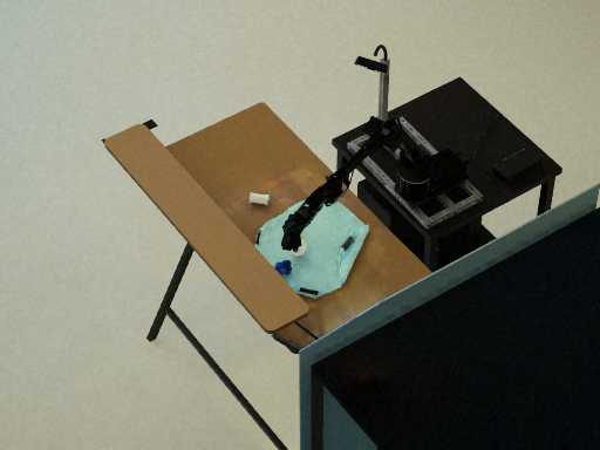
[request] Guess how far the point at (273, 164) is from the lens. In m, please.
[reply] 4.67 m
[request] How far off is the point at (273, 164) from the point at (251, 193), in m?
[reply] 0.15 m
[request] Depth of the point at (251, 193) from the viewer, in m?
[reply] 4.55 m
